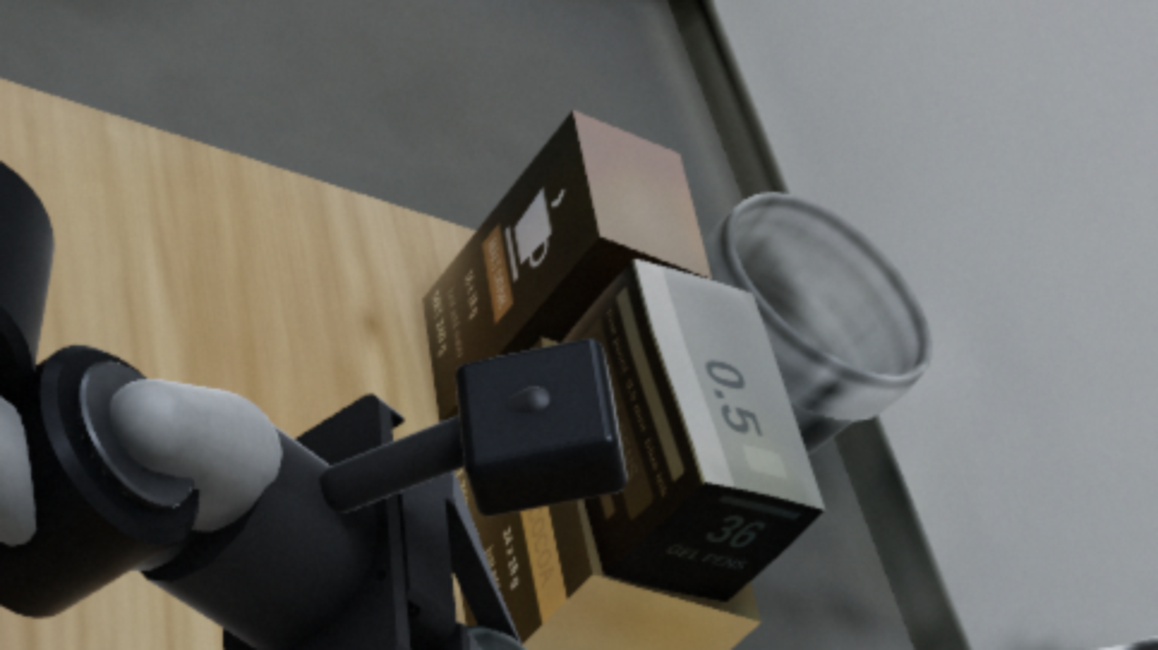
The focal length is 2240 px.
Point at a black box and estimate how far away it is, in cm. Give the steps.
Pixel: (674, 365)
Opposite edges: (623, 268), (732, 597)
Span in pixels = √((732 - 623)² + (597 - 268)²) = 347 px
Actual span ≈ 16.2 cm
Distance = focal length · actual span / span in pixels = 2240 · 16.2 / 347 = 104.6 cm
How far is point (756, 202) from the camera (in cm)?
252.2
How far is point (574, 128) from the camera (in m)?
1.15
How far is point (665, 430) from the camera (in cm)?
100.4
